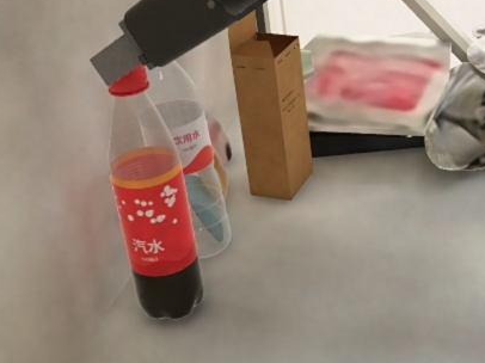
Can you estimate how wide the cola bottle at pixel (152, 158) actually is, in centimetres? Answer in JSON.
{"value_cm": 5.8}

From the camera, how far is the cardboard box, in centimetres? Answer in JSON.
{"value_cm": 86.7}

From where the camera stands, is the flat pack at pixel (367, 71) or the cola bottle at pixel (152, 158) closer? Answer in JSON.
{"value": "cola bottle"}

